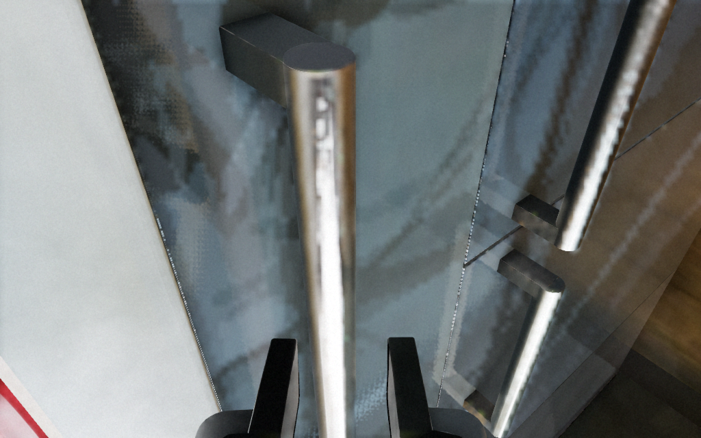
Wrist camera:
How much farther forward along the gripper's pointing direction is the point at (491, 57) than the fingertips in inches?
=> 3.3
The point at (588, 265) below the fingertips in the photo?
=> no
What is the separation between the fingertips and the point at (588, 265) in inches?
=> 14.8
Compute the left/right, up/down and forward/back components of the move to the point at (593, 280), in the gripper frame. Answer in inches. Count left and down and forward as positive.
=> [-9.2, 5.7, 12.8]
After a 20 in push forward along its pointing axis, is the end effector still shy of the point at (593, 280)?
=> no
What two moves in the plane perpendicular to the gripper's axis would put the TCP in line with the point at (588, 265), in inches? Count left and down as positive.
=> [-8.2, 4.4]
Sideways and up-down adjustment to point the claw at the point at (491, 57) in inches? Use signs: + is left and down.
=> [-2.2, -3.1]
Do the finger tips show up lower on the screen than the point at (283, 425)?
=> no
